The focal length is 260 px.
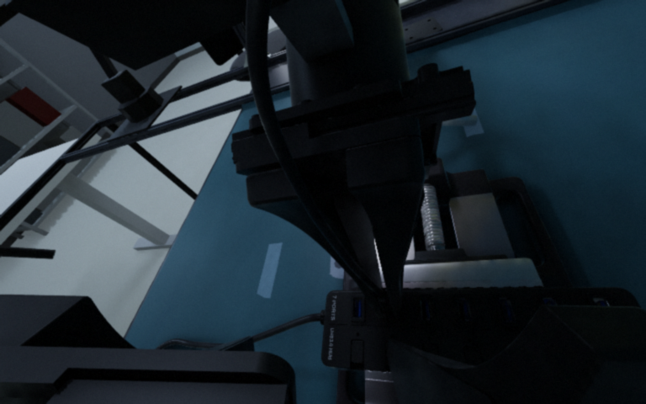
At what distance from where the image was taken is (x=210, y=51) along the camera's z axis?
1.663 meters

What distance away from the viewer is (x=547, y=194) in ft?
0.748

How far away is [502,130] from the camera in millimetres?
286

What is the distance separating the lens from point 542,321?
47 millimetres

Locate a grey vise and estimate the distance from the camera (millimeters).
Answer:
(468, 267), 164 millimeters

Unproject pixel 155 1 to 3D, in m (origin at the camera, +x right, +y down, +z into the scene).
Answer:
(-0.035, -0.041, 0.054)

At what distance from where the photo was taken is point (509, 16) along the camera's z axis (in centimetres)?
38.7

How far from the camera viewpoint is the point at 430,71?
2.96 inches

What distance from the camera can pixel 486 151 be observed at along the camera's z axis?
27.7 cm

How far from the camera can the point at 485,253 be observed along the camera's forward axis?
0.189 metres

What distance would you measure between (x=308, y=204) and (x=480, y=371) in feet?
0.204

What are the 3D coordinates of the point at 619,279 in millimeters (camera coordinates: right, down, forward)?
(202, 52, 178)

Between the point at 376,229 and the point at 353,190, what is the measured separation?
0.121ft

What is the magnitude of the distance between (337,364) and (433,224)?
119mm

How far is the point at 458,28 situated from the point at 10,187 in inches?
61.49

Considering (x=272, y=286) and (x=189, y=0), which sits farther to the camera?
(x=272, y=286)

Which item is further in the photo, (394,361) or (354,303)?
(354,303)

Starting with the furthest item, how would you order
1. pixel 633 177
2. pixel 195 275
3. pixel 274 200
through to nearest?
pixel 195 275, pixel 633 177, pixel 274 200

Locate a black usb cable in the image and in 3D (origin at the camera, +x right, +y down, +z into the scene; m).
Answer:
[260,79], at (-0.012, -0.023, 0.050)
